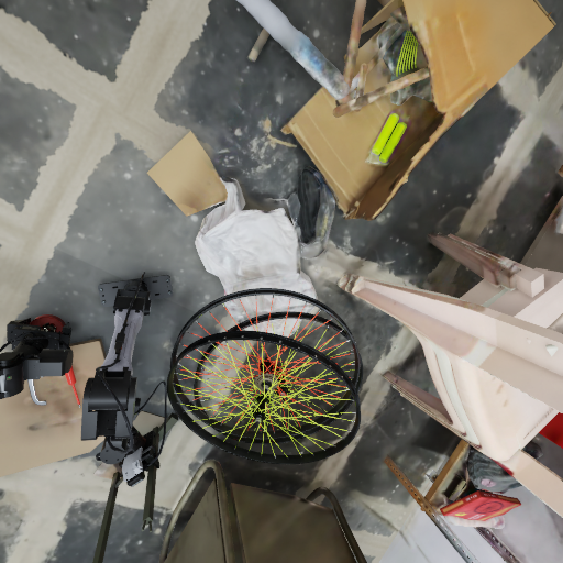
Estimate how far from the lens the crumpled white sheet material at x=254, y=254 is.
A) 94.0 cm
B) 45.7 cm

A)

Tell me if the plastic chair at x=481, y=393 is beyond 100 cm from the camera.
A) Yes
B) No

B)

For the red packet at x=474, y=503 and the black bicycle wheel at x=301, y=348, whose distance to the camera is larger?
A) the red packet
B) the black bicycle wheel

A)

Quick one: depth of the tan cardboard sheet at x=177, y=168?
A) 168.9 cm
B) 92.8 cm

B)

Need depth of the dark green metal stand at x=112, y=470 from the camera.
A) 108.0 cm
B) 170.2 cm

A)

depth check: the surface at x=406, y=97 beyond the surface at x=4, y=58?
A) No
B) Yes

B)

What's the camera depth reading for the surface at x=470, y=355?
A) 109.7 cm
B) 172.1 cm
C) 69.9 cm

C)

distance camera the surface at x=15, y=501
A) 692.2 cm
B) 364.9 cm
C) 192.4 cm
D) 101.4 cm

D)

